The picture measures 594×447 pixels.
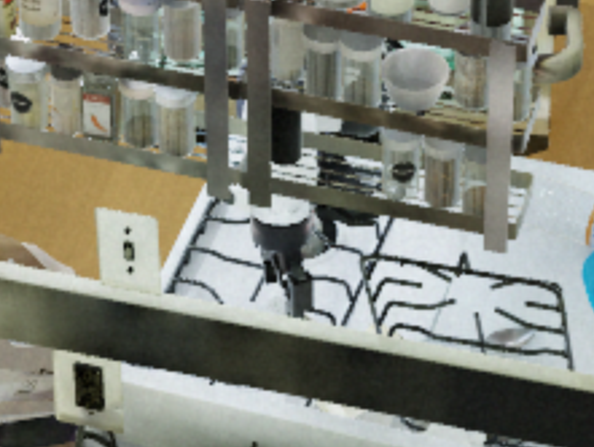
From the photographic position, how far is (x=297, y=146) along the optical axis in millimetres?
3863

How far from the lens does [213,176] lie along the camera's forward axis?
3.86 m

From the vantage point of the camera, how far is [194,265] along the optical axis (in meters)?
4.48

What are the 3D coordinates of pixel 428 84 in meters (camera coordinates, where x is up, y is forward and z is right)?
(0.148, 3.778, 0.140)

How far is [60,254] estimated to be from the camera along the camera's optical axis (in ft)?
19.08

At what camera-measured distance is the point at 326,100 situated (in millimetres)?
3741

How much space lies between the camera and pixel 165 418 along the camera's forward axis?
164.98 inches

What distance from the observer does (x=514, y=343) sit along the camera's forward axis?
4330 millimetres

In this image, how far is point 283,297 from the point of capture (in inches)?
175.15

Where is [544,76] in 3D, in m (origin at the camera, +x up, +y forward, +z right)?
(0.198, 4.796, 0.335)

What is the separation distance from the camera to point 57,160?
598.6cm
